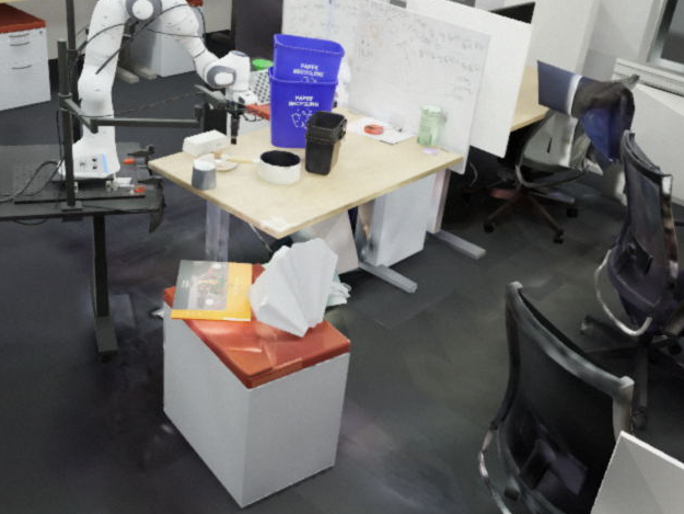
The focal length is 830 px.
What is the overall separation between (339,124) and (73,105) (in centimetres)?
104.6

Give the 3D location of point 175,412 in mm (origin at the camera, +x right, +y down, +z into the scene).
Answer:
(-606, 566, 3014)

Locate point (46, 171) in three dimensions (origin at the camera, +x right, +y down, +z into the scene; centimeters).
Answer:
(-112.0, -32.3, 313.5)

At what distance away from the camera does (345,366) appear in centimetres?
273.8

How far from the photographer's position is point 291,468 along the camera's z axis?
9.244 feet

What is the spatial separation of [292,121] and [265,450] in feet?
4.718

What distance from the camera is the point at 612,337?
146.83 inches

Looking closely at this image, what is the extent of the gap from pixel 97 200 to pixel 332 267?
0.962 metres

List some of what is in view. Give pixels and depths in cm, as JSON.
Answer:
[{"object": "light green patterned container", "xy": [429, 122], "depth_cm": 368.0}, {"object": "black bin", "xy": [335, 122], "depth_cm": 339.1}, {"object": "orange food box", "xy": [206, 297], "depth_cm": 274.8}, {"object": "blue recycling bin", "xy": [320, 59], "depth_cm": 336.0}, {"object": "white marble-patterned sheet", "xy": [394, 135], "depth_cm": 380.8}, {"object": "white pot", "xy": [273, 172], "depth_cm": 319.4}]

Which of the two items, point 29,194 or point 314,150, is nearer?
point 29,194

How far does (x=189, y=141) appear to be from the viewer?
11.025 ft

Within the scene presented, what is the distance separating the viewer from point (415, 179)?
345.5cm

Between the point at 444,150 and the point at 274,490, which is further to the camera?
the point at 444,150

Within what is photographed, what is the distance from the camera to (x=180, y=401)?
2.956 metres

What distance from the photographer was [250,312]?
2.699 meters

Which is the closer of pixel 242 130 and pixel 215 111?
pixel 242 130

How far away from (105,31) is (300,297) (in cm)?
112.6

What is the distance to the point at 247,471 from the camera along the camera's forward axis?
2.677 m
